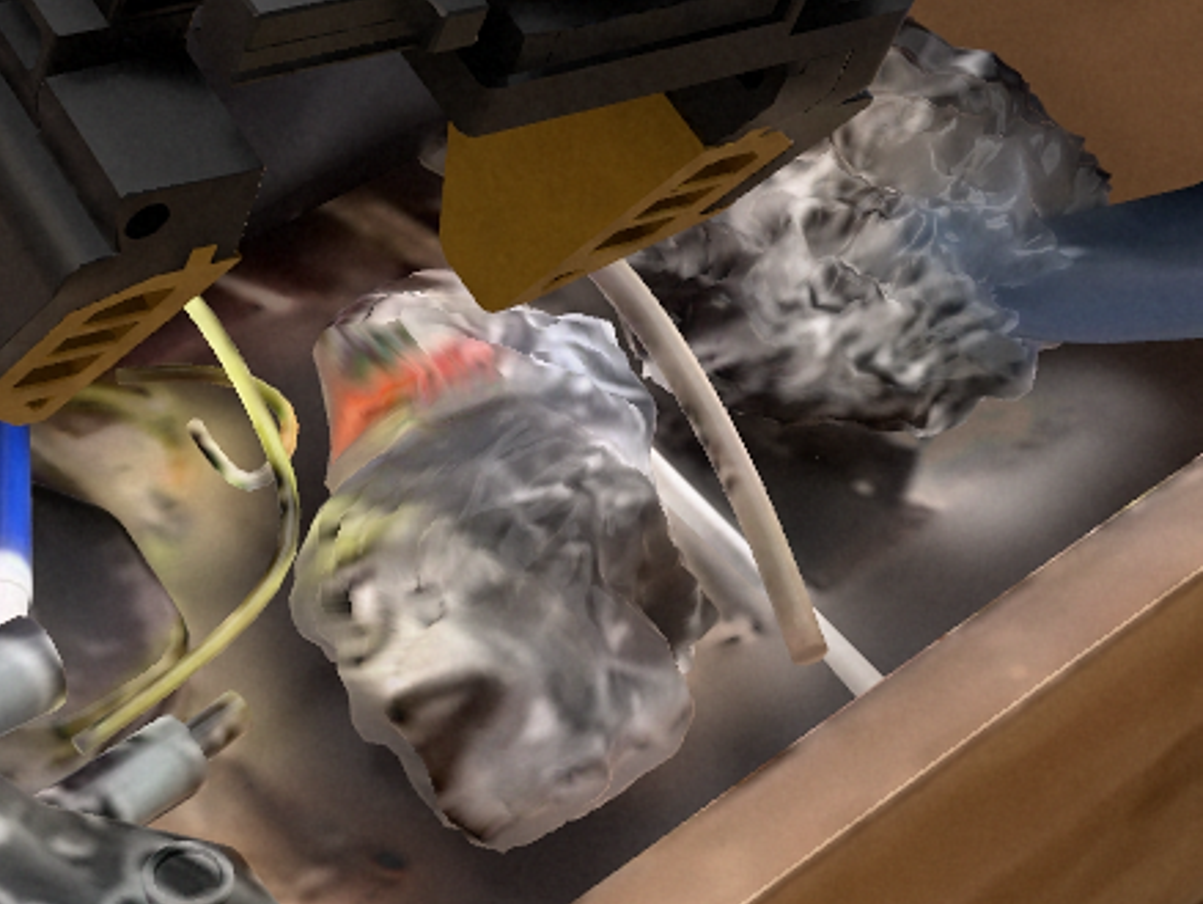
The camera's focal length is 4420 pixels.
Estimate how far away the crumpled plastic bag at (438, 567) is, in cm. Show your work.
Actual size ≈ 6.7 cm
Opposite edges: (291, 613), (661, 500)
Size in pixels = √((661 - 291)² + (613 - 500)²) = 387 px
Depth = focal length × actual size / size in pixels = 4420 × 6.7 / 387 = 76.5 cm
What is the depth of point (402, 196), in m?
0.843
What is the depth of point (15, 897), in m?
0.656
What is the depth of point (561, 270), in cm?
60.4
